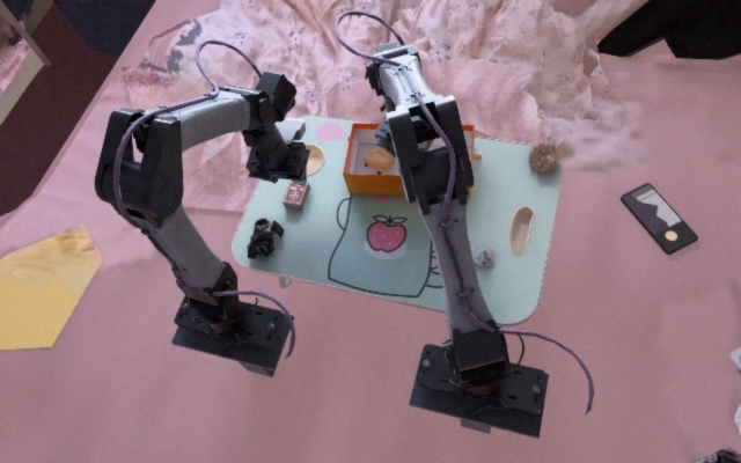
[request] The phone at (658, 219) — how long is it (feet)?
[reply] 0.5
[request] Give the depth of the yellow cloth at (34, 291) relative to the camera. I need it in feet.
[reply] 4.6
